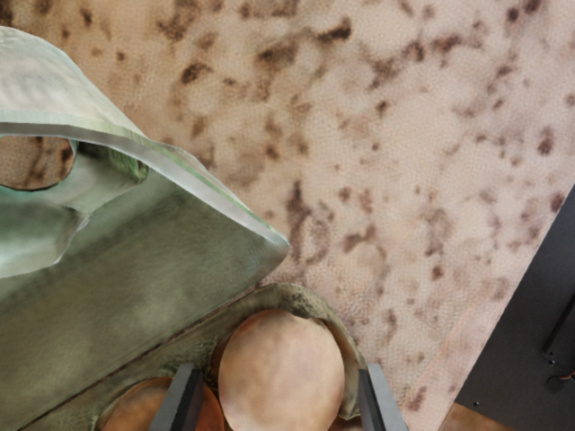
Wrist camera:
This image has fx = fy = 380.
> Point (508, 373) is how far from point (277, 75)? (in cm) Reply in plain English.
~84.6 centimeters
> between point (508, 373) and point (258, 256) which is further from camera
Reply in plain English.
Point (508, 373) lies farther out.
> Is the separation between point (98, 211) and the camera under 20 centimeters?
Yes.
